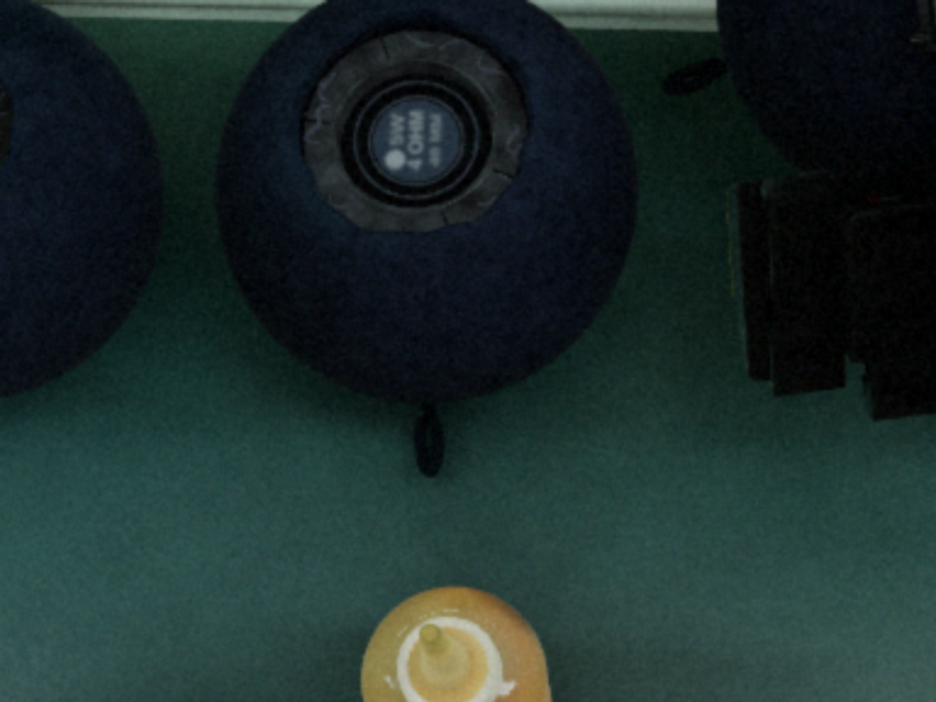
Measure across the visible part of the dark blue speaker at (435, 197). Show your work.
Real size ≈ 12.6 cm
Edges: (275, 37), (577, 340)
Apparent size = √((577 - 275)² + (340 - 37)²) = 428 px
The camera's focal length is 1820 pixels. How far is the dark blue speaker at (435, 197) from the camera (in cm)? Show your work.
Distance from the camera = focal length · real size / apparent size = 1820 · 12.6 / 428 = 53.6 cm
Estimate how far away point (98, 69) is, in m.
0.55
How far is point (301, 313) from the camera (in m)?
0.53
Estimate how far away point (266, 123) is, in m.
0.52
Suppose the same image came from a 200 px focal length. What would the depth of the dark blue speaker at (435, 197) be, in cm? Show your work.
Distance from the camera = focal length · real size / apparent size = 200 · 12.6 / 428 = 5.9 cm
